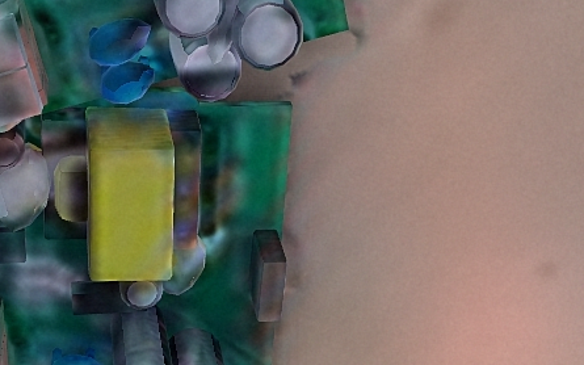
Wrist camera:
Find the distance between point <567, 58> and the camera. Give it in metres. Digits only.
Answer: 0.138
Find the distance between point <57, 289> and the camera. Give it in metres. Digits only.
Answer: 0.137
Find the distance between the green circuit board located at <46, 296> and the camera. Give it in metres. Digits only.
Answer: 0.137
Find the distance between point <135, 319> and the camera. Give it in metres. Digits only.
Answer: 0.135
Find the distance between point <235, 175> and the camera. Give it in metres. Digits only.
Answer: 0.133
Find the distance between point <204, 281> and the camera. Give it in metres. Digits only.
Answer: 0.140
